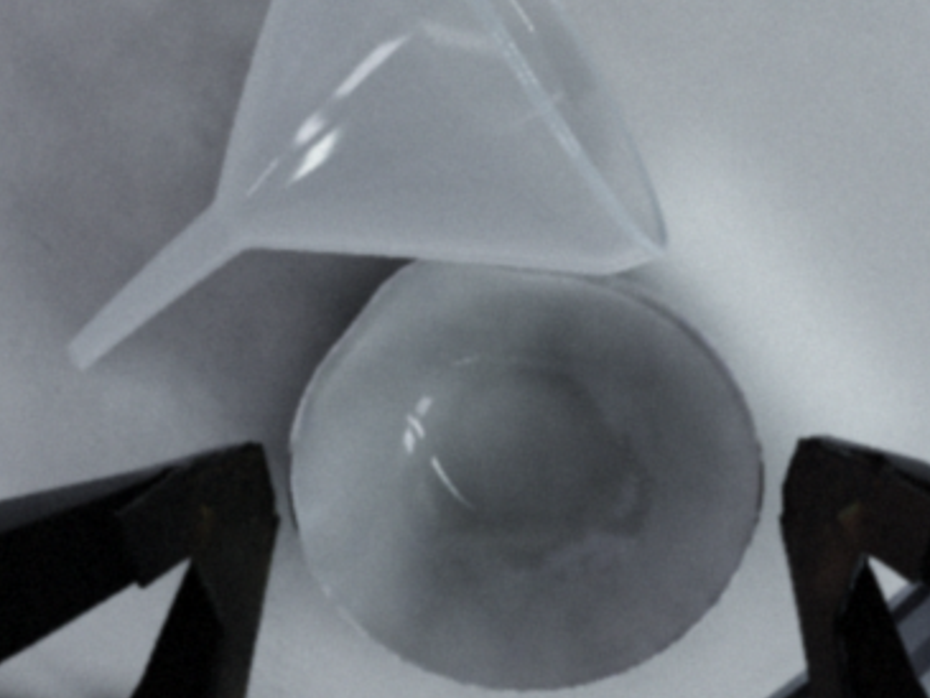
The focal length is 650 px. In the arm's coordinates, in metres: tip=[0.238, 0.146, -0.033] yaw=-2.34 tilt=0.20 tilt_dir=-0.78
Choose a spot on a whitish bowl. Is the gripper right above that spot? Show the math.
Whitish bowl: at (587, 406)
Spot straight below the gripper: (527, 438)
Error right in the picture ~ 0.010 m
Error up in the picture ~ 0.005 m
Picture right, in the arm's axes = (cos(yaw), sin(yaw)) = (cos(-2.34), sin(-2.34)) = (-0.696, -0.718)
Picture up, in the arm's axes = (-sin(yaw), cos(yaw)) = (0.718, -0.696)
Move = error right * picture right + error up * picture up = 0.010 * (-0.696, -0.718) + 0.005 * (0.718, -0.696) = (-0.003, -0.011) m
New position = tip + move = (0.238, 0.146) + (-0.003, -0.011) = (0.235, 0.135) m
Length of the move = sqrt((-0.003)**2 + (-0.011)**2) = 0.011 m
Lined up (within 0.02 m)? 0.011 < 0.02, so yes
